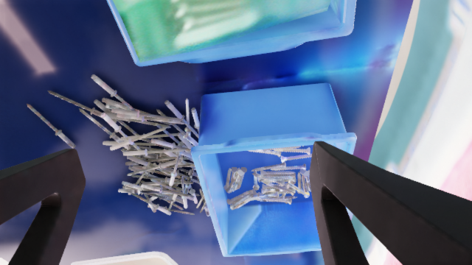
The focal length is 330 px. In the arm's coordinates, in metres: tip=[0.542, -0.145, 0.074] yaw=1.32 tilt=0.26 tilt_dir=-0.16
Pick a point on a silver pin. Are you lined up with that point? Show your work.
Silver pin: pixel (118, 129)
Where the gripper would land: (203, 60)
Gap right in the picture ~ -0.067 m
Gap up in the picture ~ -0.084 m
Picture right, in the arm's axes = (cos(yaw), sin(yaw)) = (cos(1.32), sin(1.32)) = (0.248, 0.969)
Picture up, in the arm's axes = (-sin(yaw), cos(yaw)) = (-0.969, 0.248)
Move = gap right * picture right + gap up * picture up = -0.067 * (0.248, 0.969) + (-0.084) * (-0.969, 0.248) = (0.065, -0.086) m
Target = tip + move = (0.542, -0.145) + (0.065, -0.086) = (0.607, -0.231) m
Length of the move = sqrt(0.065**2 + (-0.086)**2) = 0.108 m
Lined up (within 0.02 m)? 0.108 >= 0.02, so no
